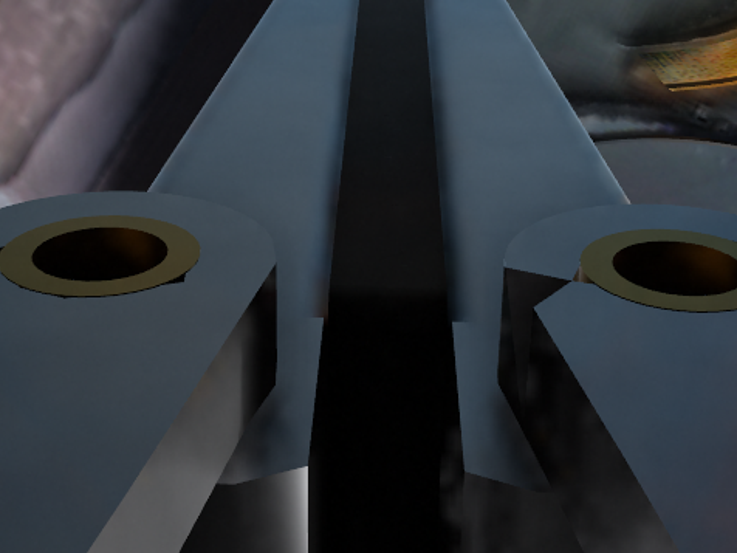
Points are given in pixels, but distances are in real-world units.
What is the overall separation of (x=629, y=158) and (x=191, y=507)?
118 mm

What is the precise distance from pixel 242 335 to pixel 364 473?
0.018 meters

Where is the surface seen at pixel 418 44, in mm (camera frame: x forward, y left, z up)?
(84, -3, 14)

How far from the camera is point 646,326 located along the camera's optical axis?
1.48 inches

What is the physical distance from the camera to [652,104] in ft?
0.499

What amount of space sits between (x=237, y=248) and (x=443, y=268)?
0.046ft

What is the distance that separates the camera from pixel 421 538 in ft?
0.183

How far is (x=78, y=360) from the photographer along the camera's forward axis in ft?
0.116

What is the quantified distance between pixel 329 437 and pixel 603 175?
0.059 ft

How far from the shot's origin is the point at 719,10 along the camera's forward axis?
0.484 ft

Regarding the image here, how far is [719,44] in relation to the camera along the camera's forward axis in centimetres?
14.7

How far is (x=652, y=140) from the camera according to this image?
146mm

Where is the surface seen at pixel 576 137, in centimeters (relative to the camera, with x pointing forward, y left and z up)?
(6.6, -1.0, 0.7)

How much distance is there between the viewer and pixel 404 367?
0.052 m

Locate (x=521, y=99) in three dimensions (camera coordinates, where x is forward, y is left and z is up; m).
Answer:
(0.071, -0.008, 0.009)

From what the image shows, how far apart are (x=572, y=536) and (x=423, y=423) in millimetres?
15

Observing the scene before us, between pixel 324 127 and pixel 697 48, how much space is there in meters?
0.091

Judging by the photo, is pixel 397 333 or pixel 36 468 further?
pixel 397 333

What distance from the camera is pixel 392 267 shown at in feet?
0.177
